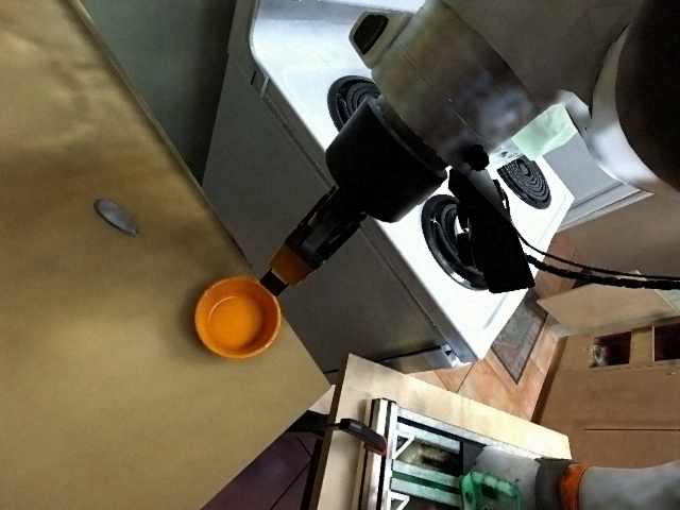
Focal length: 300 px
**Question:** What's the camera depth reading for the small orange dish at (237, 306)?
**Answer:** about 306 millimetres

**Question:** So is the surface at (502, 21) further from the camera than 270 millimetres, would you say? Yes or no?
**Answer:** no

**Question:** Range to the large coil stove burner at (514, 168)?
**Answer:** about 769 millimetres

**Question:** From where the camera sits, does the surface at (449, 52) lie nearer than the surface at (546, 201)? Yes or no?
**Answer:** yes

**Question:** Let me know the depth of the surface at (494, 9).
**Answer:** about 129 millimetres

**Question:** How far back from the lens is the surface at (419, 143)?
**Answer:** about 171 millimetres

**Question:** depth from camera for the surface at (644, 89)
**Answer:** about 74 millimetres

